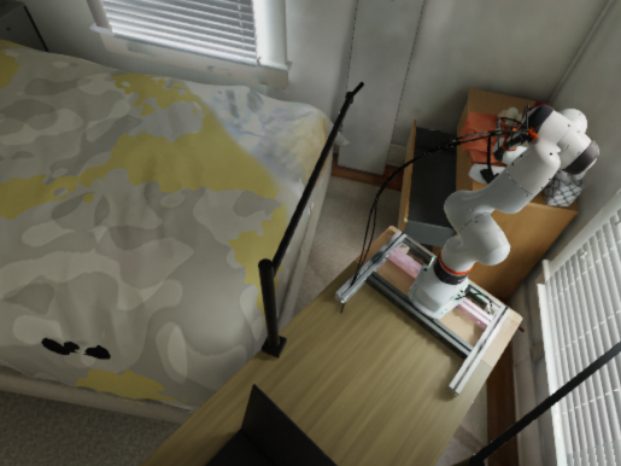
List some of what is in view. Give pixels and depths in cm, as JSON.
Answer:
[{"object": "long grey board", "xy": [375, 51], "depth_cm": 220.4}]

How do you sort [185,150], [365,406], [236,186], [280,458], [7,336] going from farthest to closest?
[185,150] → [236,186] → [7,336] → [365,406] → [280,458]

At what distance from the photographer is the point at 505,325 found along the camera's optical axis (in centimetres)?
139.4

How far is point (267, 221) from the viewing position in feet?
5.594

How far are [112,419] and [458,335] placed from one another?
150.2 cm

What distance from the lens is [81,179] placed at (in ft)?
5.830

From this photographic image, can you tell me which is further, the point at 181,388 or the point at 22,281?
the point at 22,281

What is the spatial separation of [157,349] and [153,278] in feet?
0.805

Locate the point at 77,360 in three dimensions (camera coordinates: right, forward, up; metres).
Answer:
(-0.761, 1.480, -0.421)

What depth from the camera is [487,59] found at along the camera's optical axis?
2.115 metres

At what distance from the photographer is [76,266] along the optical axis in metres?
1.530

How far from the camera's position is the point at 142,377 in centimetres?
143.7

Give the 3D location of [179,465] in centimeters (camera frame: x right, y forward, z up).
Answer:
(-33.7, 113.9, -60.9)

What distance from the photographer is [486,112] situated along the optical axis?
6.740 feet

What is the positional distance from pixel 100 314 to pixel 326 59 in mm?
1774

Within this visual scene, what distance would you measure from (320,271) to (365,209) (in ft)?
1.822

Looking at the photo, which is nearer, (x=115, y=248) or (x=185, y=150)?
(x=115, y=248)

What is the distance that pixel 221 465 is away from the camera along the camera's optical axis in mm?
1121
